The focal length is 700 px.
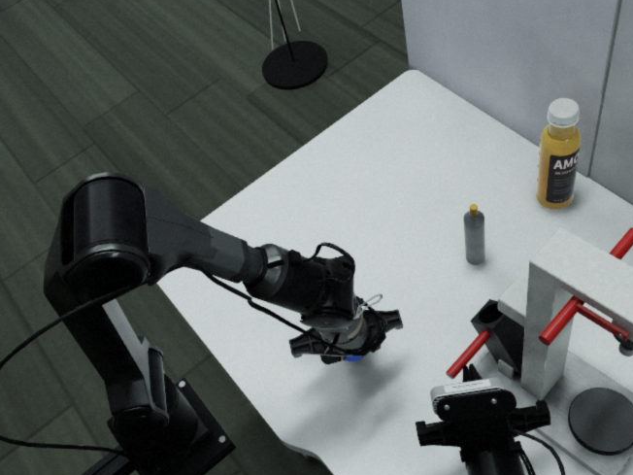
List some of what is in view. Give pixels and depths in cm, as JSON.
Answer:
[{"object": "grey machine", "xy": [562, 272], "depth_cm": 64.8}, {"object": "orange juice bottle", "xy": [559, 173], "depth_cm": 98.3}, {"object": "grey cylinder", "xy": [472, 245], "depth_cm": 98.7}]

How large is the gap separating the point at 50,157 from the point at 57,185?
0.147 metres

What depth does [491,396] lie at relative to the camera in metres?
0.706

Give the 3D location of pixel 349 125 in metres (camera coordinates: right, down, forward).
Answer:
(0.058, -0.198, 1.242)

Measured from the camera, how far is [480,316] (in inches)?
34.63

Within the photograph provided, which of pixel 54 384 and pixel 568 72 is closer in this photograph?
pixel 568 72

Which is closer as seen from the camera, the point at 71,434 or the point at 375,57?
the point at 71,434

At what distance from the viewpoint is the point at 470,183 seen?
1.116 meters

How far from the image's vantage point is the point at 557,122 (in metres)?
0.916

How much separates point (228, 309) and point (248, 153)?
1.297 metres

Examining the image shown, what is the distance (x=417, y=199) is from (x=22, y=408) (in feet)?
4.455

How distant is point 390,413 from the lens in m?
0.928

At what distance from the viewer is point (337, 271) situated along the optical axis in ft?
2.451

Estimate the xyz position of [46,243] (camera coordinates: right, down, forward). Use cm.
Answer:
(-86.6, 1.8, 225.9)

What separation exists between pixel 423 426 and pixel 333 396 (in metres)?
0.193

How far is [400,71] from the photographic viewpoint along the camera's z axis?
238.7cm

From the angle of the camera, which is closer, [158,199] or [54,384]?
[158,199]

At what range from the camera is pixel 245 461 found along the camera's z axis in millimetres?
1713
